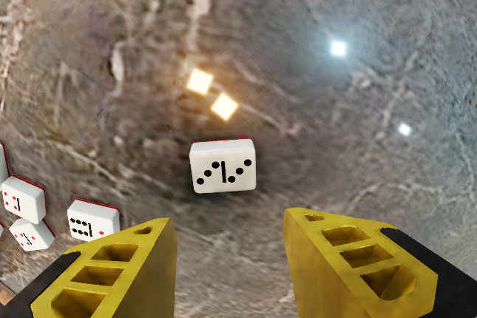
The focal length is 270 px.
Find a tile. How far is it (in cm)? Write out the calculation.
Pixel: (220, 162)
Edges: (190, 168), (255, 163)
Size in the image = √((255 − 190)² + (168 − 163)²) = 65 px
Actual size ≈ 2.9 cm
Depth = focal length × actual size / size in the image = 270 × 2.9 / 65 = 12.0 cm
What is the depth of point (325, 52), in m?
0.111
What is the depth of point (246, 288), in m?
0.166
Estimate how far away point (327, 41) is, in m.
0.109
